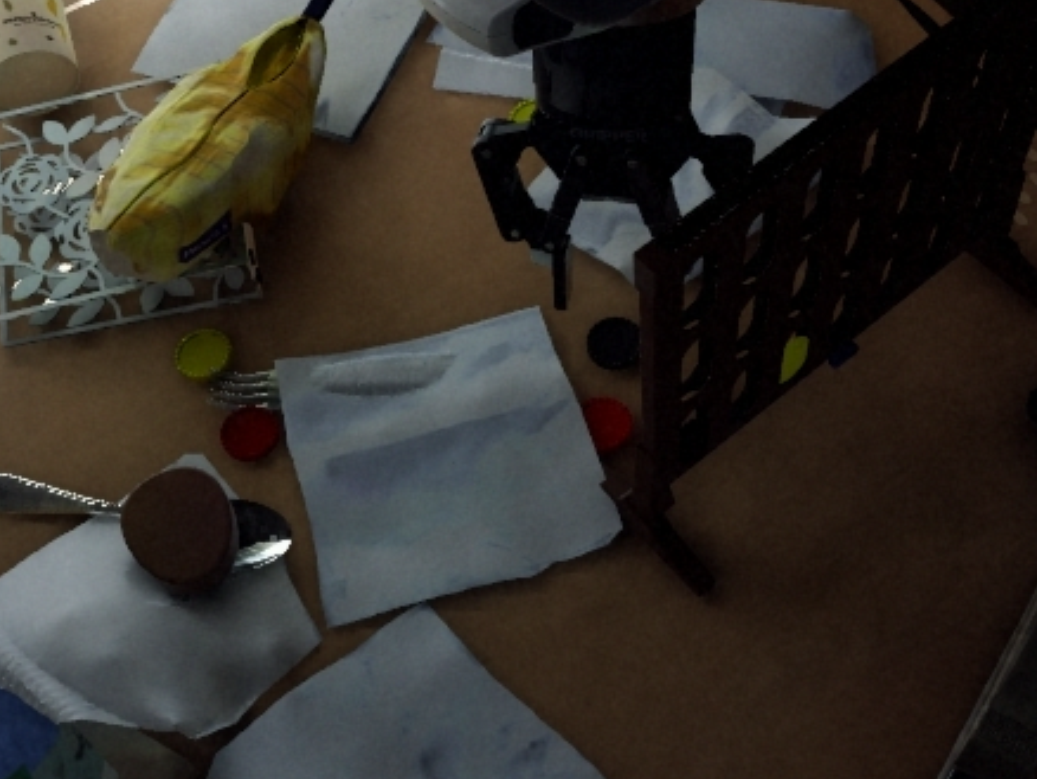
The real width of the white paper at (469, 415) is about 0.159 m.
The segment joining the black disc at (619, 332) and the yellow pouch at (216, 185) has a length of 0.238 m.
